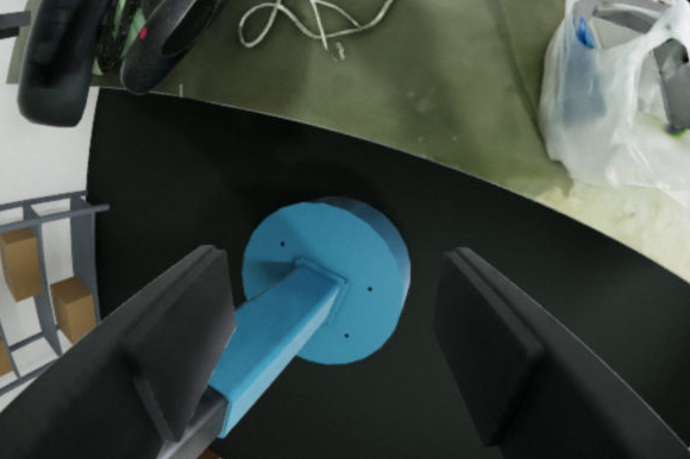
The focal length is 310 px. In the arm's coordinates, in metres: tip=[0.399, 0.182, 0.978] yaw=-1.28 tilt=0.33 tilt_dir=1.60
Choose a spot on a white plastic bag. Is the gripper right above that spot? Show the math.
White plastic bag: pixel (609, 36)
Spot straight below the gripper: (431, 180)
Gap right in the image ≈ 0.160 m
Gap up in the image ≈ 0.147 m
Image right, in the arm's axes = (cos(yaw), sin(yaw)) = (cos(-1.28), sin(-1.28)) = (0.287, -0.958)
Image up, in the arm's axes = (-sin(yaw), cos(yaw)) = (0.958, 0.287)
Move = gap right × image right + gap up × image up = 0.160 × (0.287, -0.958) + 0.147 × (0.958, 0.287) = (0.187, -0.111) m
Goal = tip + move = (0.399, 0.182) + (0.187, -0.111) = (0.586, 0.071) m
Distance to move = √(0.187² + (-0.111)²) = 0.217 m
Lined up (within 0.02 m)? 0.217 ≥ 0.02, so no
